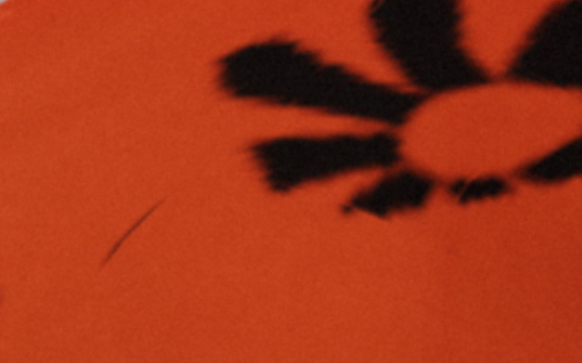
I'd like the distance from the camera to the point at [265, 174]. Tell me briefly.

The depth at the point at [265, 174] is 211mm.

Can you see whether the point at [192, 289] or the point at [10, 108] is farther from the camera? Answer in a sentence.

Of the point at [192, 289] and the point at [10, 108], the more distant from the viewpoint is the point at [10, 108].

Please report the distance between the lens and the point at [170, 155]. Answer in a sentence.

Along the camera's viewing axis, the point at [170, 155] is 215mm out.

